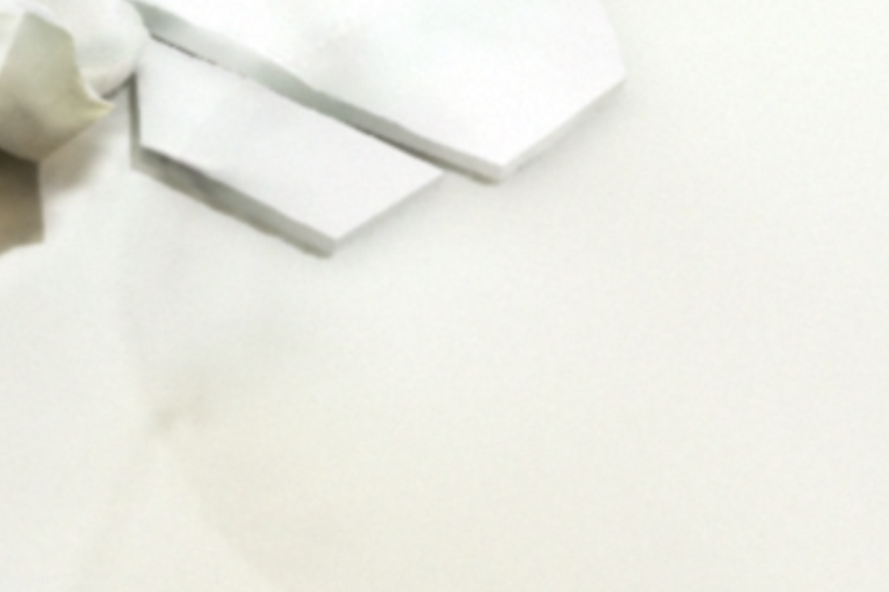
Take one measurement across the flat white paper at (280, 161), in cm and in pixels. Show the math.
True size ≈ 5.4 cm
Opposite edges: (135, 94), (394, 215)
Size in the image = √((394 - 135)² + (215 - 94)²) = 286 px
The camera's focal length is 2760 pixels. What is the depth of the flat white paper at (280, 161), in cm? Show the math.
Distance = focal length · true size / size in the image = 2760 · 5.4 / 286 = 52.1 cm
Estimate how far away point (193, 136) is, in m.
0.50
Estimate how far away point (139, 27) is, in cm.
51.6
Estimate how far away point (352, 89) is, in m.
0.52
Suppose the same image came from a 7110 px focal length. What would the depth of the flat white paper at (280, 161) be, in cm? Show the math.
Distance = focal length · true size / size in the image = 7110 · 5.4 / 286 = 134.2 cm
